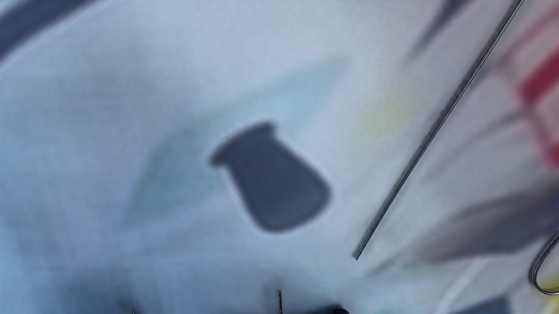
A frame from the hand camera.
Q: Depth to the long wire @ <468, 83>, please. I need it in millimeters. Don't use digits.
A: Eighty-six millimetres.
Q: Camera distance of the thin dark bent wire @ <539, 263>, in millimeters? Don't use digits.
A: One hundred two millimetres.
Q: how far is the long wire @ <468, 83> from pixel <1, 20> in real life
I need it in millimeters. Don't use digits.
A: Eighty-four millimetres.
